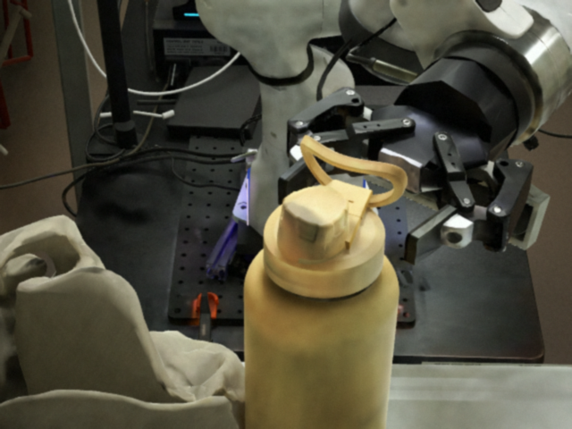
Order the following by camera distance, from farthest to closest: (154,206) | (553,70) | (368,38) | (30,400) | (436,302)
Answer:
(154,206) → (436,302) → (368,38) → (553,70) → (30,400)

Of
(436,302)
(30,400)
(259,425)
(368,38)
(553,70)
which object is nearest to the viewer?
(30,400)

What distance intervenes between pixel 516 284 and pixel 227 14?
528mm

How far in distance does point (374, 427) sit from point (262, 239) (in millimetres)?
790

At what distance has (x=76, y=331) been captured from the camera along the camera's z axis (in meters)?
0.713

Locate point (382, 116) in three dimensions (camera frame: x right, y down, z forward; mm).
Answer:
(61, -62, 777)

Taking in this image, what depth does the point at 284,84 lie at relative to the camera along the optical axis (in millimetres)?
1372

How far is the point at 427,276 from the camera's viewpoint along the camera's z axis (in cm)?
156.0

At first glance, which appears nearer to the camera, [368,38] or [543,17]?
[543,17]

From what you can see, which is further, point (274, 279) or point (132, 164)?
point (132, 164)

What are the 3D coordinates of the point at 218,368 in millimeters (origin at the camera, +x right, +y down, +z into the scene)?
(-44, 101, 801)

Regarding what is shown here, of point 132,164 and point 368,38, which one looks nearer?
point 368,38

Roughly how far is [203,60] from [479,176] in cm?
116.0

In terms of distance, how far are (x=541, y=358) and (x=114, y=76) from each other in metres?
0.697

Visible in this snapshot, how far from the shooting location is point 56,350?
722 mm

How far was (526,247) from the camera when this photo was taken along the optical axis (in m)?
0.838

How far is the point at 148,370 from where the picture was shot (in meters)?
0.688

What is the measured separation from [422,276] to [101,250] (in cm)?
41.7

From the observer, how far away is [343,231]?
26.12 inches

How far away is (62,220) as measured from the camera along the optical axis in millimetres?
767

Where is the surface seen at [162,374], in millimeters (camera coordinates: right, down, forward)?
(-70, 90, 689)

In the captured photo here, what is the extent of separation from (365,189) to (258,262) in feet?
0.247

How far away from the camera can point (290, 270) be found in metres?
0.667
